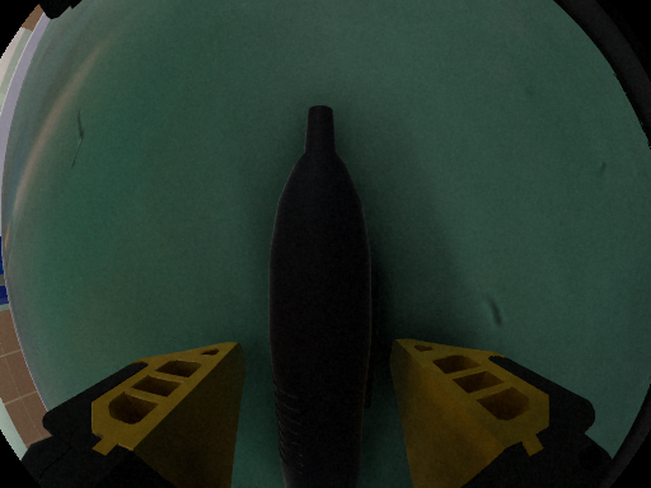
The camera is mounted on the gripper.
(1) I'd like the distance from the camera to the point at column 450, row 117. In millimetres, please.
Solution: 79mm
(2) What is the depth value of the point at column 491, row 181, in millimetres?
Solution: 77mm
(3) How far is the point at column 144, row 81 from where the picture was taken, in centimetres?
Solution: 11.6cm
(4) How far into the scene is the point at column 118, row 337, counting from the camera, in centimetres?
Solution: 13.3cm
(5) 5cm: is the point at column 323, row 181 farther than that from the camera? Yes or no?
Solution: yes
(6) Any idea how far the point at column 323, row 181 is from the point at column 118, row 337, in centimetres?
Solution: 18.1cm
